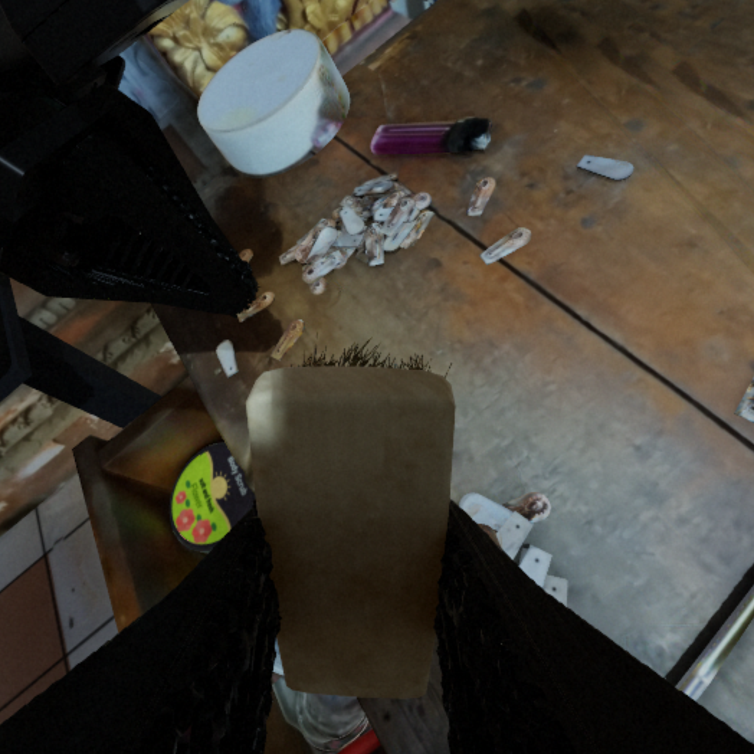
Input: Along the gripper's pointing direction, would the white round plastic container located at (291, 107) lie beyond a 20 cm advance? True or false?
Output: True.
Input: Along the approach vector, what's the offset from the TCP to the purple lighter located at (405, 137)? Answer in a sentence.
Output: Projected onto the approach axis, the distance from the fingertips to the purple lighter comes to 28.5 cm.
Input: Left of the end effector or right of it, where's the white round plastic container? Answer in a sentence.
Output: The side of the gripper that the white round plastic container is on is the left.
Input: How do I reposition the tool tip sideways and up or down so it's aimed at the purple lighter? Answer in a sentence.
Output: Aiming the tool tip at the purple lighter without moving forward requires 3.4 cm right and 5.1 cm up.
Input: left/right + up/down from the gripper's centerline to the long shiny metal strip
Answer in a sentence.
Output: Aiming the tool tip at the long shiny metal strip without moving forward requires 12.5 cm right and 7.2 cm down.
Input: Work out how far the long shiny metal strip is from the camera's viewpoint. Answer in a sentence.
Output: From where the picture was taken, the long shiny metal strip is about 16.3 cm away.
